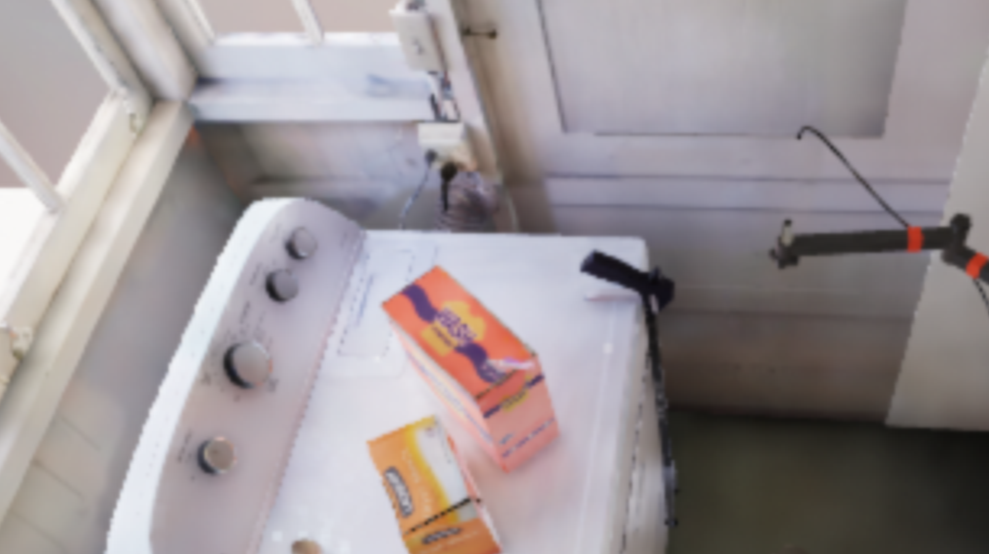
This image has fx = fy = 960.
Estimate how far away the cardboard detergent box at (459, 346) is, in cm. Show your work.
True size ≈ 30.6 cm
Opposite edges: (405, 288), (548, 443)
Size in the image = √((548 − 405)² + (443 − 288)²) = 211 px
Distance from the camera = focal length × true size / size in the image = 960 × 30.6 / 211 = 139.2 cm
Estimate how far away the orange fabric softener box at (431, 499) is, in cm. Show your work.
True size ≈ 10.8 cm
Opposite edges: (396, 514), (472, 482)
Size in the image = √((472 − 396)² + (514 − 482)²) = 82 px
Distance from the camera = focal length × true size / size in the image = 960 × 10.8 / 82 = 126.4 cm
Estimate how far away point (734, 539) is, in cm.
230.6
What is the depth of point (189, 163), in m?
1.77
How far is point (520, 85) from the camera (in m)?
1.62
